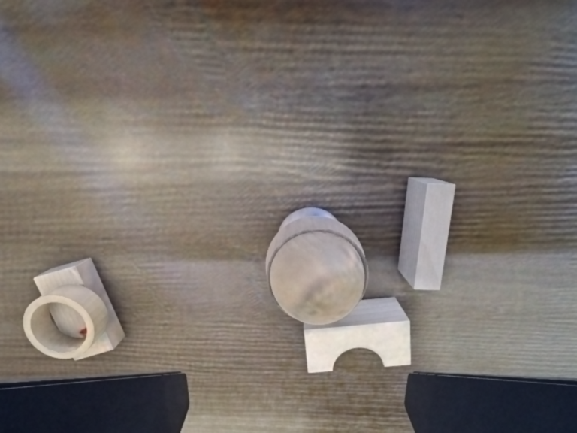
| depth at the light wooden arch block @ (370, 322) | 7.3 in |
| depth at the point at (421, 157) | 7.5 in |
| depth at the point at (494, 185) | 7.7 in |
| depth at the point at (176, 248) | 8.1 in |
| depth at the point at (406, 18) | 6.9 in |
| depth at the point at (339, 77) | 7.2 in |
